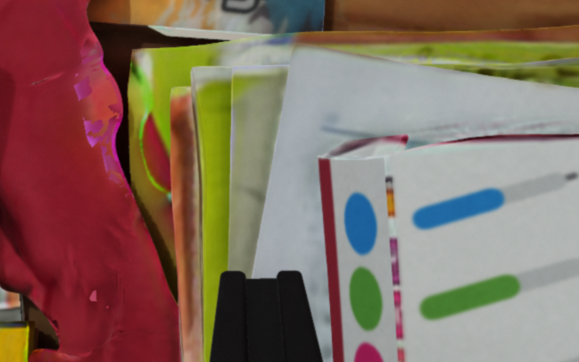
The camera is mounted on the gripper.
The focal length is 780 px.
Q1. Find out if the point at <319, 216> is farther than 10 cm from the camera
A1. Yes.

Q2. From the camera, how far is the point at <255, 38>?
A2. 25.2 cm.

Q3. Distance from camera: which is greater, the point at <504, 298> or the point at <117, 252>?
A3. The point at <117, 252>.

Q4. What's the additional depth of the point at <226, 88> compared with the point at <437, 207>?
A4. 4.8 cm.

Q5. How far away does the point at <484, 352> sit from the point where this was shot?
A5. 16.7 cm.

